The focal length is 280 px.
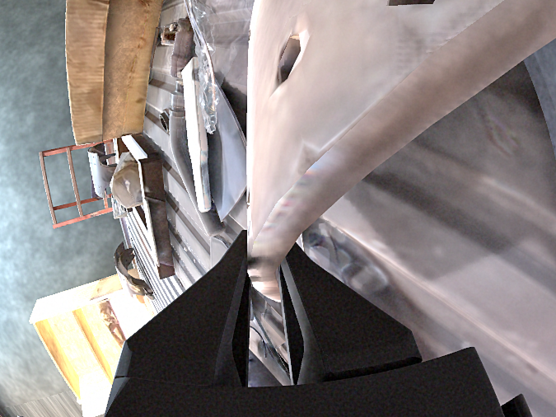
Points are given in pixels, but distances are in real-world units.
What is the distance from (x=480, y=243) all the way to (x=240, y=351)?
0.458 feet

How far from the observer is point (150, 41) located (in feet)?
1.40

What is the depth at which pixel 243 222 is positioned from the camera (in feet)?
1.08

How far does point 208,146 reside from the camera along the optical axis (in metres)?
0.34

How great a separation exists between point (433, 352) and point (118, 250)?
1.55 m

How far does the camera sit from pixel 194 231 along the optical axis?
492 mm

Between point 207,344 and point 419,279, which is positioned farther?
point 419,279

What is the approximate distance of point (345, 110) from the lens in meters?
0.04

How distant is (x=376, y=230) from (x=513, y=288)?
103 millimetres

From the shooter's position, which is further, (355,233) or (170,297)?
(170,297)

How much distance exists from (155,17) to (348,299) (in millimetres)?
548

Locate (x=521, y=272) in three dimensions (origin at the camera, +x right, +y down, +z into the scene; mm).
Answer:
(137, 37, 111)

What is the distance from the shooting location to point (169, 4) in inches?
13.84

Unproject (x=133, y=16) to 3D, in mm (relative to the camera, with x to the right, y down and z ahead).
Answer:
(-257, -340, 361)

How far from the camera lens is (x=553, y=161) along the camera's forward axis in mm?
87

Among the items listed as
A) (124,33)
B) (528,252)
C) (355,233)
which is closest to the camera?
(528,252)

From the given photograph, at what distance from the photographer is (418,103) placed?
3.2 cm

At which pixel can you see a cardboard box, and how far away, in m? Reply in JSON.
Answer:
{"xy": [126, 43], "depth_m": 0.401}
